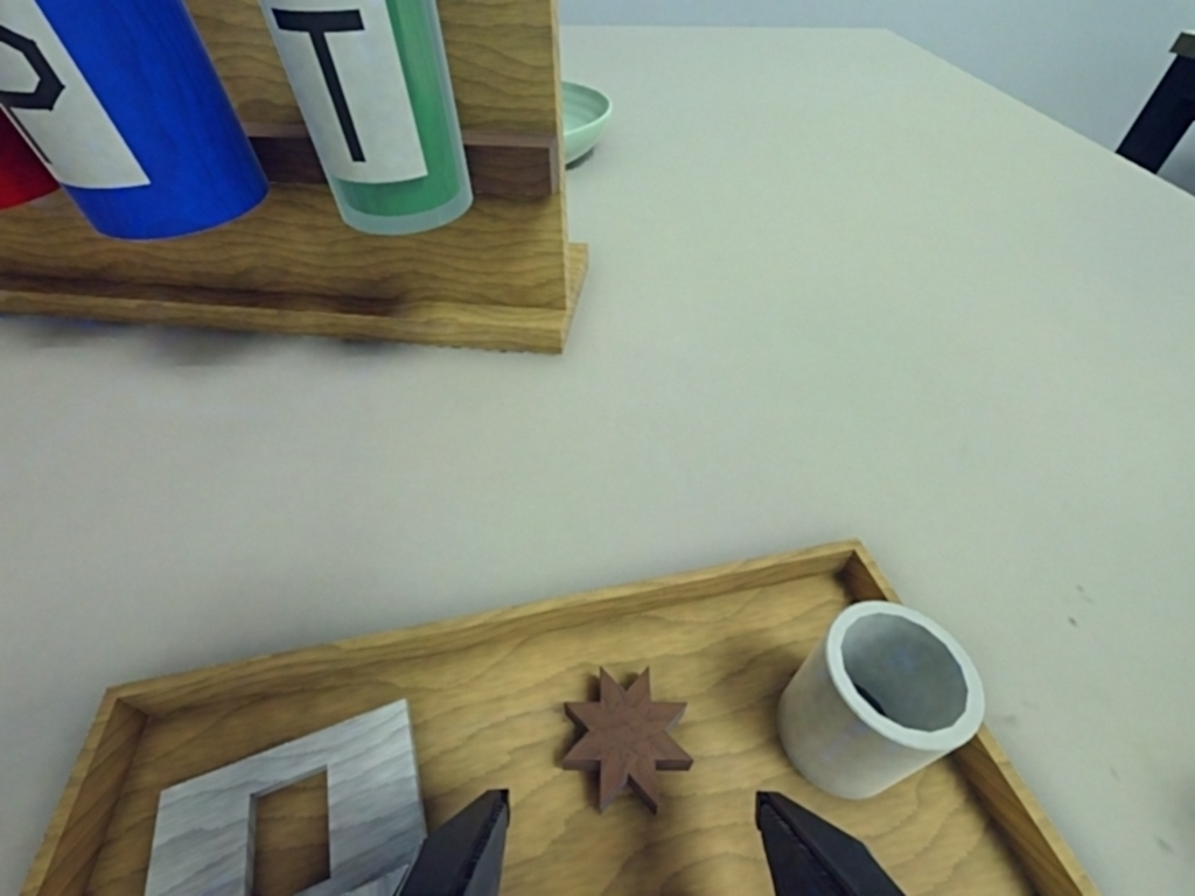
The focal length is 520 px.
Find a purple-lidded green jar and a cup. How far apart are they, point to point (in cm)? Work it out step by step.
Purple-lidded green jar: pixel (375, 137), depth ≈ 12.4 cm
Cup: pixel (861, 736), depth ≈ 8.3 cm
Offset across the image ≈ 15.3 cm
Depth offset = 12.4 - 8.3 = 4.1 cm
Straight-line distance = √(offset across the image² + depth offset²) = √(15.3² + 4.1²) = 15.8 cm
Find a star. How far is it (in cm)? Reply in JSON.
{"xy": [631, 754], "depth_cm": 10.0}
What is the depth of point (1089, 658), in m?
0.12
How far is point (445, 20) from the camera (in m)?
0.15
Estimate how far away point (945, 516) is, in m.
0.15
